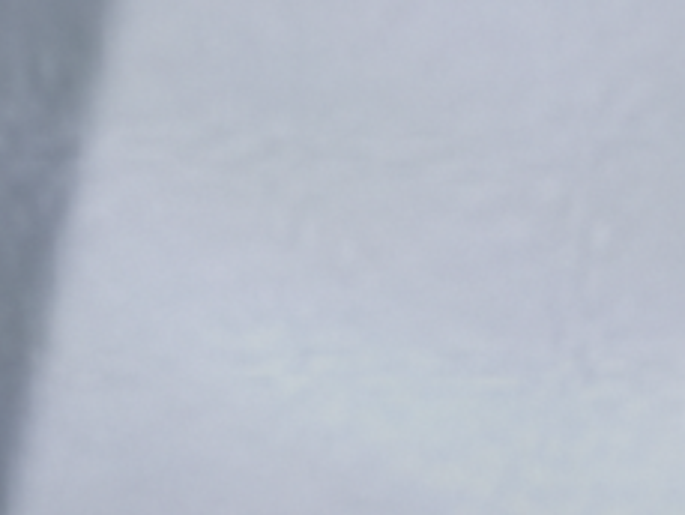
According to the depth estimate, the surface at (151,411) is 4.2 inches from the camera.
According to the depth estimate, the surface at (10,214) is 3.8 inches from the camera.
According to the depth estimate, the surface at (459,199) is 3.8 inches from the camera.
